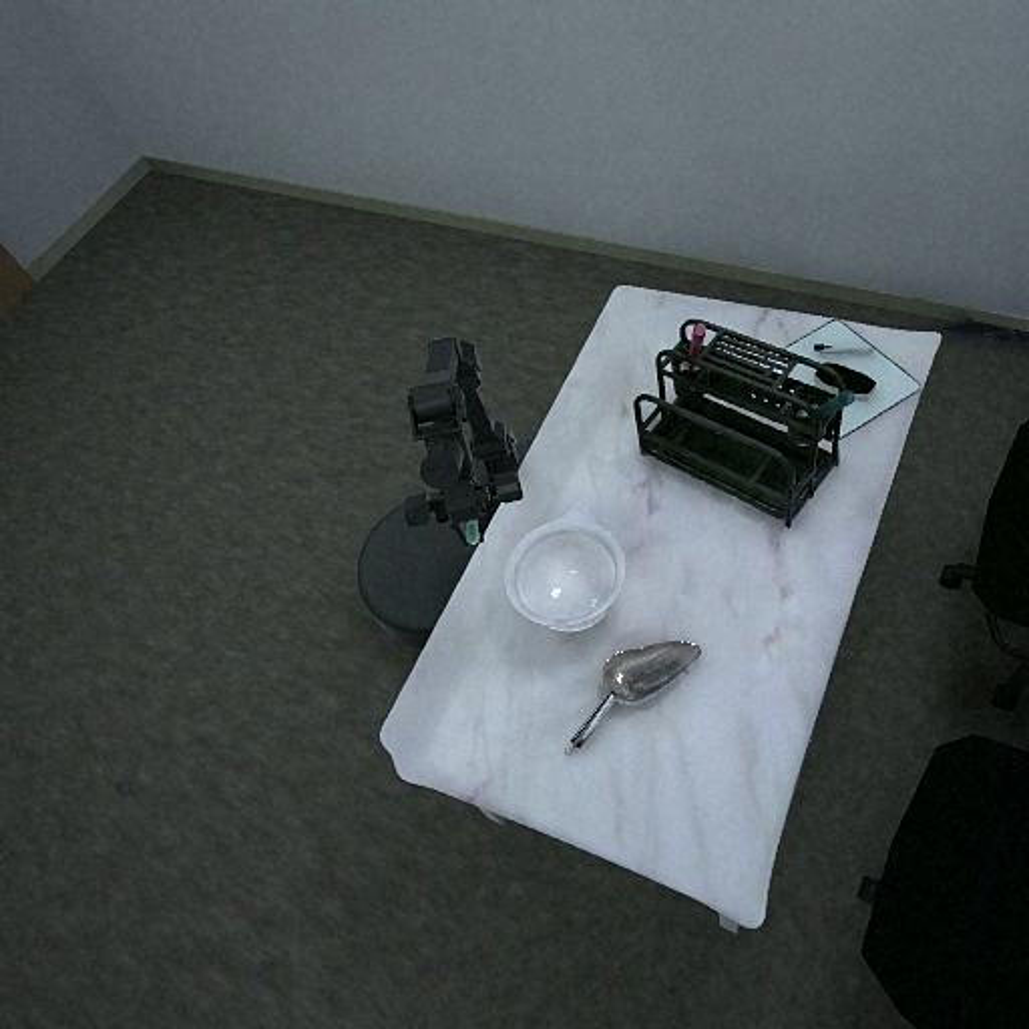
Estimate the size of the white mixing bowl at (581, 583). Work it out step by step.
Physical size ≈ 21.3 cm
Opposite edges: (524, 614), (606, 532)
Size in the image = sqrt((606 - 524)^2 + (614 - 532)^2) = 116 px
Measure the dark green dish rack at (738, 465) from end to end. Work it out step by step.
Physical size ≈ 39.4 cm
Opposite edges: (657, 372), (839, 462)
Size in the image = sqrt((839 - 657)^2 + (462 - 372)^2) = 203 px
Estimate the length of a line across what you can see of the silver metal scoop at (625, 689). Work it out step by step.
Physical size ≈ 9.4 cm
Opposite edges: (606, 663), (636, 705)
Size in the image = sqrt((636 - 606)^2 + (705 - 663)^2) = 52 px
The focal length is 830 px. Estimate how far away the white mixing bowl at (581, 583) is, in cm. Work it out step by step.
Depth = focal length * physical size / size in the image = 830 * 21.3 / 116 = 152.4 cm
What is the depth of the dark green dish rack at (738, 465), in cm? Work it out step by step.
Depth = focal length * physical size / size in the image = 830 * 39.4 / 203 = 161.1 cm
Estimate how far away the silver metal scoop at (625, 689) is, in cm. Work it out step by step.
Depth = focal length * physical size / size in the image = 830 * 9.4 / 52 = 150.0 cm
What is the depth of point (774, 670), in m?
1.45
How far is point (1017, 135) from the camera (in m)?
2.10
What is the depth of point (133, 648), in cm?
264.0
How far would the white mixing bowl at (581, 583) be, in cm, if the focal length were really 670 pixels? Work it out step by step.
Depth = focal length * physical size / size in the image = 670 * 21.3 / 116 = 123.0 cm
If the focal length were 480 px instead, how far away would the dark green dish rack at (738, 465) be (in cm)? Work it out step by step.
Depth = focal length * physical size / size in the image = 480 * 39.4 / 203 = 93.2 cm
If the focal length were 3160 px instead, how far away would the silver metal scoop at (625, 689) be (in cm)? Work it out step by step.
Depth = focal length * physical size / size in the image = 3160 * 9.4 / 52 = 571.2 cm
